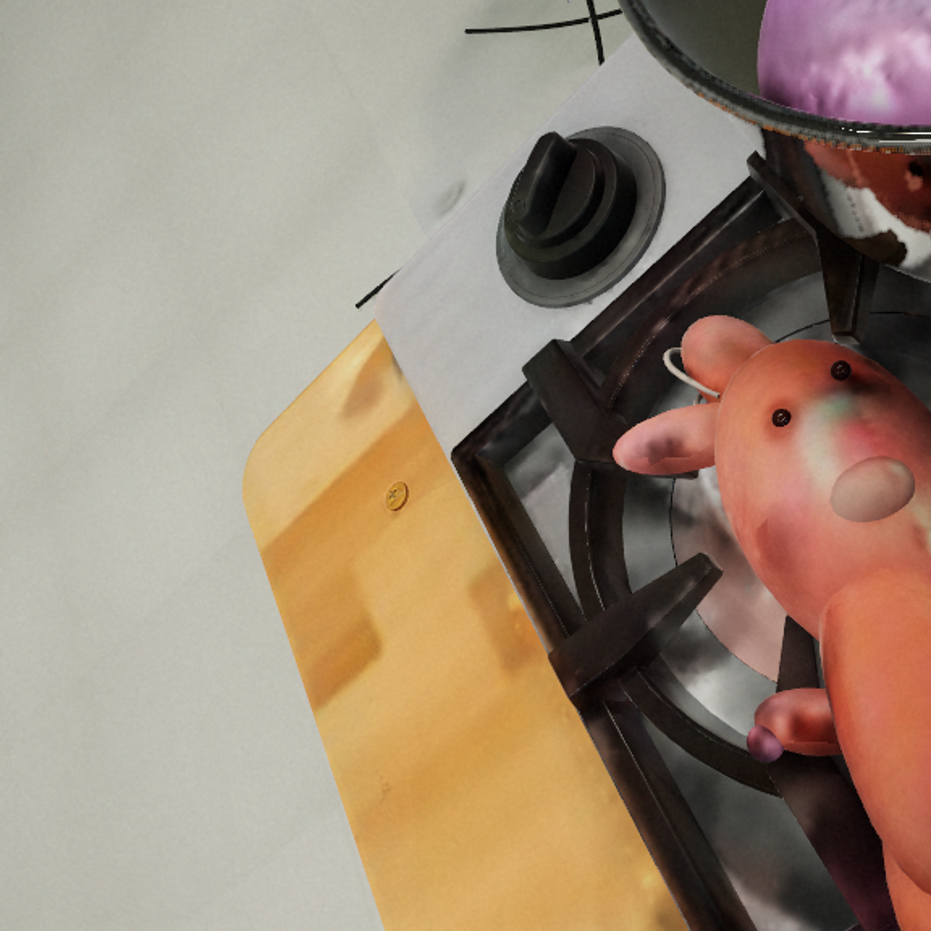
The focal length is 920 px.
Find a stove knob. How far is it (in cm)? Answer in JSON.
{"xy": [587, 180], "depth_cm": 22.1}
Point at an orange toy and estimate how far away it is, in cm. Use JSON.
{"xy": [807, 492], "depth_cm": 14.2}
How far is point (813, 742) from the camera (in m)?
0.14
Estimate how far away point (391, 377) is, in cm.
28.5
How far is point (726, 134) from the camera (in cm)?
22.0
